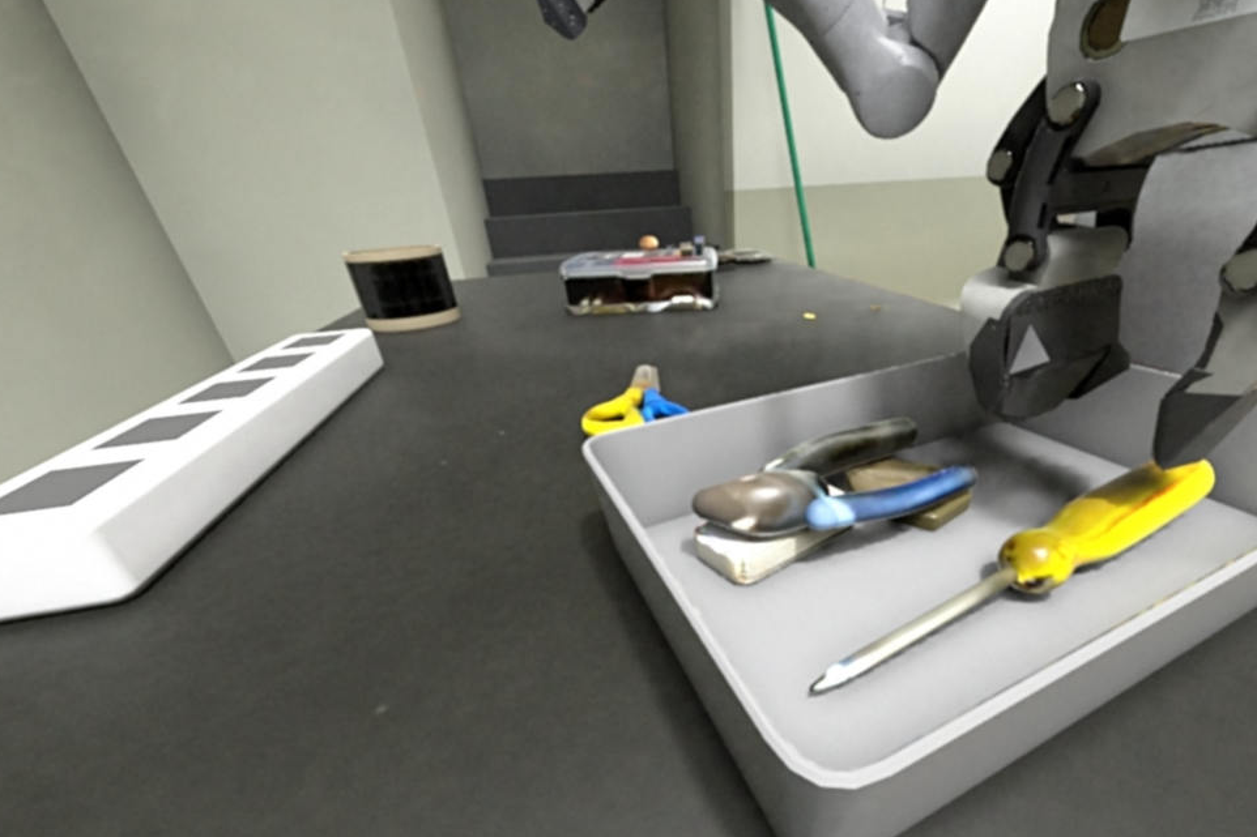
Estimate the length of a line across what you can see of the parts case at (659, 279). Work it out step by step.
Real span ≈ 15.5 cm
Endpoints: (564, 283), (714, 278)
Span in the image = sqrt((714 - 564)^2 + (283 - 278)^2) = 150 px
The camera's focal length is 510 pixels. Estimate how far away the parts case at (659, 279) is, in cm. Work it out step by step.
Depth = focal length * real span / span in the image = 510 * 15.5 / 150 = 52.7 cm
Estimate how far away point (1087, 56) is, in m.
0.119
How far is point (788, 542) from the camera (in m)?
0.156
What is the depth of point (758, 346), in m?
0.398
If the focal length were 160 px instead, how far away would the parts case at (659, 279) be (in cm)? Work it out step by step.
Depth = focal length * real span / span in the image = 160 * 15.5 / 150 = 16.5 cm
